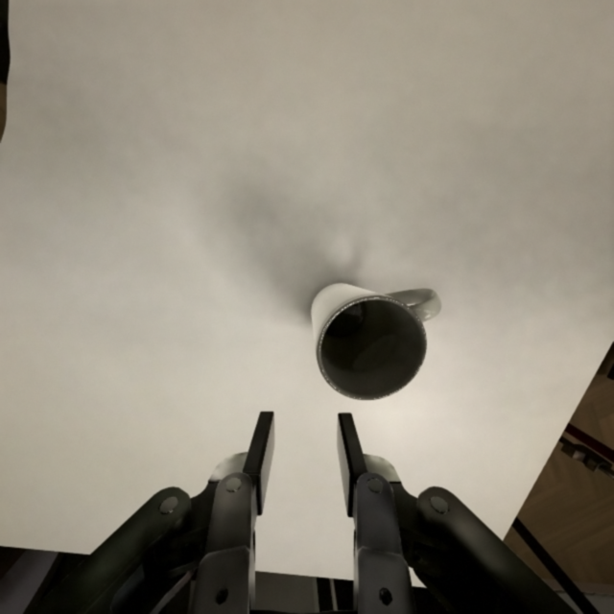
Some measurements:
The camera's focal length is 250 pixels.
Q1. Report the depth value at point (565,142). Report lengths in cm. Roughly is fine. Return JSON.
A1. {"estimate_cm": 29}

Q2. Judging from the image, how far is point (565,142) from the white cup near (373,360)? Report lengths in cm. Roughly is fine. Return JSON.
A2. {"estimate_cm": 34}

Q3. depth of point (18,221)
Report lengths in cm. Roughly is fine. Return JSON.
A3. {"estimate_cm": 26}

